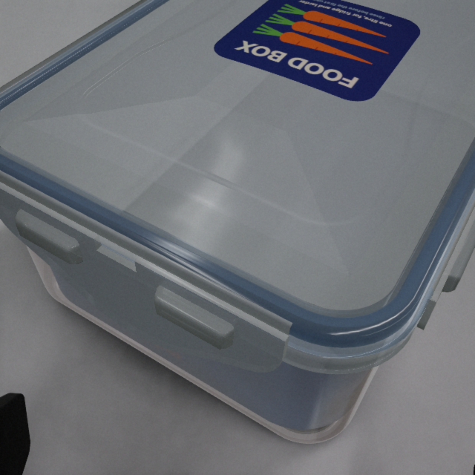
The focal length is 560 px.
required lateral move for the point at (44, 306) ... left
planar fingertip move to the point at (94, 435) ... 4.5 centimetres left, then 3.5 centimetres down
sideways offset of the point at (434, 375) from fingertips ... 5.6 centimetres right
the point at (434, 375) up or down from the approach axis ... down
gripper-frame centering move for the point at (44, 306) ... 7.0 centimetres left, then 1.6 centimetres down
